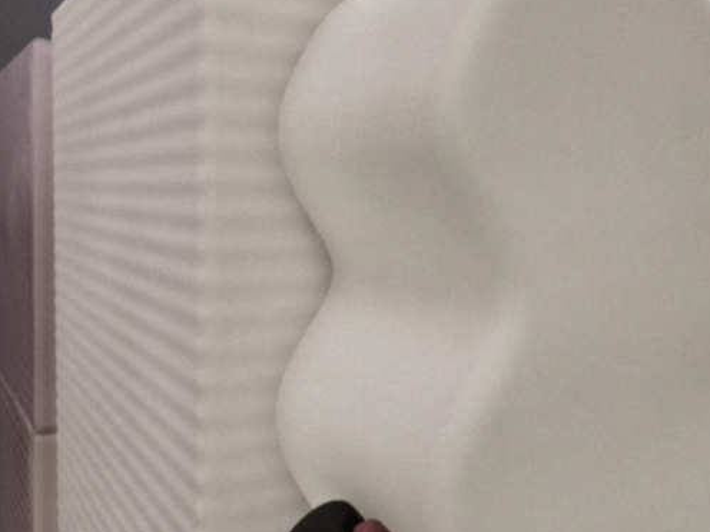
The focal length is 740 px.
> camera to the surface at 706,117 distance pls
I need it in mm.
122 millimetres from the camera.
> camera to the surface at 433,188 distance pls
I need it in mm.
103 millimetres from the camera.
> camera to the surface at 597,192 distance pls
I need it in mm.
110 millimetres from the camera.
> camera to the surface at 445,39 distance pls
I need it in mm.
98 millimetres from the camera.
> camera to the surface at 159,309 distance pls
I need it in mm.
153 millimetres from the camera.
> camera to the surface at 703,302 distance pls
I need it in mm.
126 millimetres from the camera.
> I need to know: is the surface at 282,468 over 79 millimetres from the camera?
yes
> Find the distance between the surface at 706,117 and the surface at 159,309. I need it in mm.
Close to 108 millimetres.
